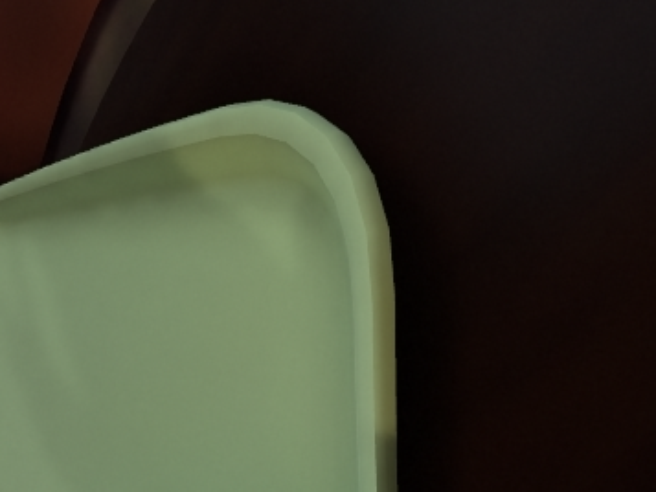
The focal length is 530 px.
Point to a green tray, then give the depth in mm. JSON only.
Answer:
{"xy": [158, 325], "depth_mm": 120}

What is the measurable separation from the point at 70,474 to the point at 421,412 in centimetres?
14.9

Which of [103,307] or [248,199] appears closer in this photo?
[248,199]

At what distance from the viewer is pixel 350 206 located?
0.069 m

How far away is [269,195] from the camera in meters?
0.095

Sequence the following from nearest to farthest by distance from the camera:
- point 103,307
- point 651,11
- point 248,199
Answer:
1. point 651,11
2. point 248,199
3. point 103,307

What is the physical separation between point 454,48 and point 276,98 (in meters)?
0.036

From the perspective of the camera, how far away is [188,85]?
0.114m

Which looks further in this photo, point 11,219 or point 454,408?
point 11,219

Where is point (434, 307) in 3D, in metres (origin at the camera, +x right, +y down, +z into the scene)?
(0.016, 0.009, 0.079)

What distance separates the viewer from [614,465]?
6.2 cm

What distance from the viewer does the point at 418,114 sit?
7.9 cm

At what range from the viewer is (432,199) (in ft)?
0.258

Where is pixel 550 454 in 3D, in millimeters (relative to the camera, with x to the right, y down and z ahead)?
(32, 30, 68)

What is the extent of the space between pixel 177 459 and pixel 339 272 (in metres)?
0.070

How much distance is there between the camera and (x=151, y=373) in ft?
0.405

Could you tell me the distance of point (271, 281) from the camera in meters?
0.096

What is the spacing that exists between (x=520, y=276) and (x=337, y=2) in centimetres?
5.7
